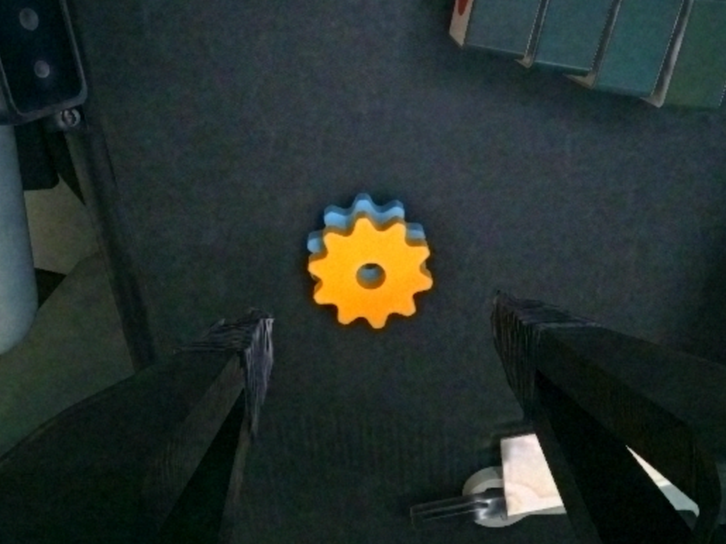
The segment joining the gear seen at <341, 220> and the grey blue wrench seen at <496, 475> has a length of 170 millimeters.
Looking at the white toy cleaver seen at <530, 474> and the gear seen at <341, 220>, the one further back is the white toy cleaver.
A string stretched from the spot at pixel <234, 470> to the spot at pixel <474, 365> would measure 215 millimeters.
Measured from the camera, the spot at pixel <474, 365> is 317 millimeters away.
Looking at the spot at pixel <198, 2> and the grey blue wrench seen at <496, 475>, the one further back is the grey blue wrench seen at <496, 475>.
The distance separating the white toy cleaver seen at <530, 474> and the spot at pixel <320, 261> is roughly 168 millimeters.
